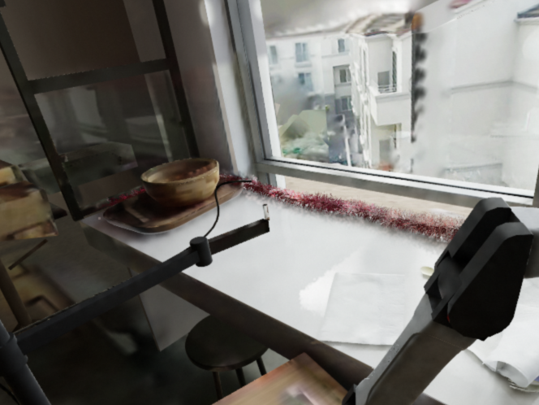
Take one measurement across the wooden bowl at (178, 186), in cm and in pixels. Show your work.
Physical size ≈ 31.0 cm
Edge pixels: (145, 190), (219, 175)
Apparent size = √((219 - 145)² + (190 - 175)²) = 76 px
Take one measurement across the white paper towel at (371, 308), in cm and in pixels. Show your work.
Physical size ≈ 18.3 cm
Edge pixels: (326, 306), (404, 310)
Apparent size = √((404 - 326)² + (310 - 306)²) = 78 px
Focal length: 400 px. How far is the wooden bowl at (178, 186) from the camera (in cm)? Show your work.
Depth = focal length · physical size / apparent size = 400 · 31.0 / 76 = 163.2 cm
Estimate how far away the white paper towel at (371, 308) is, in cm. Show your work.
Depth = focal length · physical size / apparent size = 400 · 18.3 / 78 = 93.8 cm
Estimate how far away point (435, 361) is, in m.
0.473
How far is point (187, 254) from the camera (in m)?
0.728
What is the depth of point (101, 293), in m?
0.644
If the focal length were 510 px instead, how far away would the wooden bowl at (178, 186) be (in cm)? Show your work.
Depth = focal length · physical size / apparent size = 510 · 31.0 / 76 = 208.0 cm
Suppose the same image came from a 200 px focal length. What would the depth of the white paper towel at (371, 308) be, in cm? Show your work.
Depth = focal length · physical size / apparent size = 200 · 18.3 / 78 = 46.9 cm
